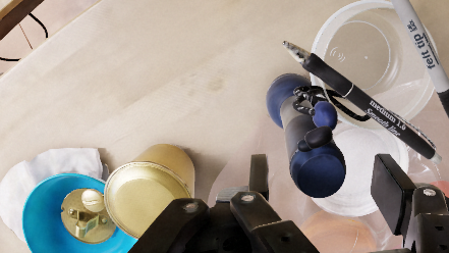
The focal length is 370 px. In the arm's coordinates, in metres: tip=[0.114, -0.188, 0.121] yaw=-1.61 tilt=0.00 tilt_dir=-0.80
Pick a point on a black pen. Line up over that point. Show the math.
Black pen: pixel (422, 147)
Going straight down, the gripper lands at: (289, 95)
Offset right in the image ≈ 0.089 m
Offset up in the image ≈ -0.017 m
Image right, in the arm's axes = (cos(yaw), sin(yaw)) = (cos(-1.61), sin(-1.61)) = (-0.039, -0.999)
Image up, in the arm's axes = (-sin(yaw), cos(yaw)) = (0.999, -0.039)
Move = offset right · image right + offset up · image up = 0.089 · (-0.039, -0.999) + (-0.017) · (0.999, -0.039) = (-0.020, -0.088) m
New position = tip + move = (0.114, -0.188) + (-0.020, -0.088) = (0.094, -0.276) m
Distance to move = √((-0.020)² + (-0.088)²) = 0.090 m
Lined up to begin with (within 0.02 m)? 0.090 ≥ 0.02, so no
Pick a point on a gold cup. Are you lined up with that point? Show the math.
Gold cup: pixel (169, 153)
Going straight down, the gripper lands at: (289, 95)
Offset right in the image ≈ -0.098 m
Offset up in the image ≈ -0.043 m
Image right, in the arm's axes = (cos(yaw), sin(yaw)) = (cos(-1.61), sin(-1.61)) = (-0.039, -0.999)
Image up, in the arm's axes = (-sin(yaw), cos(yaw)) = (0.999, -0.039)
Move = offset right · image right + offset up · image up = -0.098 · (-0.039, -0.999) + (-0.043) · (0.999, -0.039) = (-0.039, 0.100) m
New position = tip + move = (0.114, -0.188) + (-0.039, 0.100) = (0.075, -0.088) m
Distance to move = √((-0.039)² + 0.100²) = 0.107 m
Lined up (within 0.02 m)? 0.107 ≥ 0.02, so no
